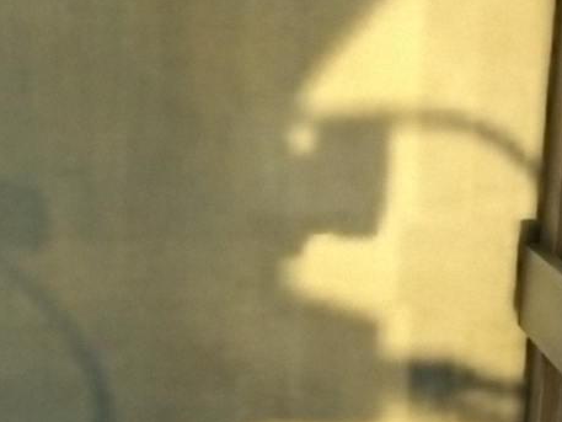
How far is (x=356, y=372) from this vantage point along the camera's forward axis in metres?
0.23

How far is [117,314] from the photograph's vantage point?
217 millimetres

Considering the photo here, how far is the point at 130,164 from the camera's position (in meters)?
0.20

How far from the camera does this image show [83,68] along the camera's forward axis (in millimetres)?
187

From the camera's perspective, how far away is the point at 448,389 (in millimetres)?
239

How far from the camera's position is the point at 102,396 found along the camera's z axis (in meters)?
0.23

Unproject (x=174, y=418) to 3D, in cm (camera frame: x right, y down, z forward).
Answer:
(-4.0, 7.4, 23.3)

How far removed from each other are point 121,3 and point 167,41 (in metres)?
0.02

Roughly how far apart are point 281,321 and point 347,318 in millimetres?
23

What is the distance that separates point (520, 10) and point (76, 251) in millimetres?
165

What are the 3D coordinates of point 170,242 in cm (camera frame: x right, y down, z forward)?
(-3.8, 1.0, 21.0)

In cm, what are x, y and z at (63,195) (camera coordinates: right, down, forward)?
(-7.3, -0.6, 20.1)

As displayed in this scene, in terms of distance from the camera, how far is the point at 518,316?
0.757 ft

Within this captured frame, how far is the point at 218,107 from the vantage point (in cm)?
19.5

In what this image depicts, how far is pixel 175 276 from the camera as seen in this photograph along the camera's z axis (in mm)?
214
